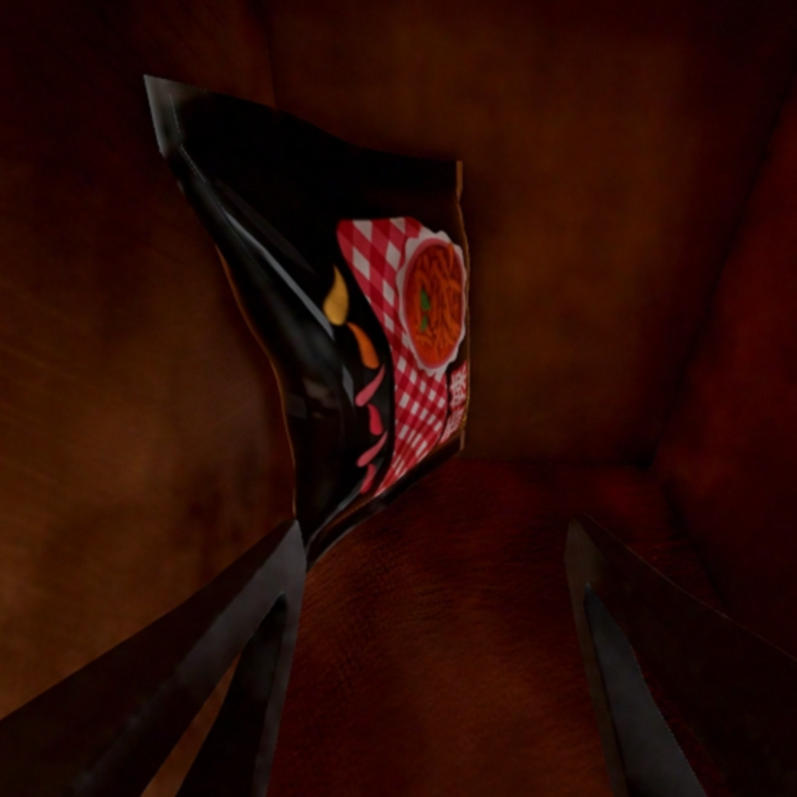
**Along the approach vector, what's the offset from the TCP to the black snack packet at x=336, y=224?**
0.091 m.

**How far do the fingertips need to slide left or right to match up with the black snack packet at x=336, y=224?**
0.031 m to the left.

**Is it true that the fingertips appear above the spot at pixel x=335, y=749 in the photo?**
Yes.

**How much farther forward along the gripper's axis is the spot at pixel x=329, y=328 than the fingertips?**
0.076 m.

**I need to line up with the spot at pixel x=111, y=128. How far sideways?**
0.073 m to the left.

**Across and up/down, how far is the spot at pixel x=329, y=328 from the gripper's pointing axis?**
0.034 m to the left, 0.019 m up.

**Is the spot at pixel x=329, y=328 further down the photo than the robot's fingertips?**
No.

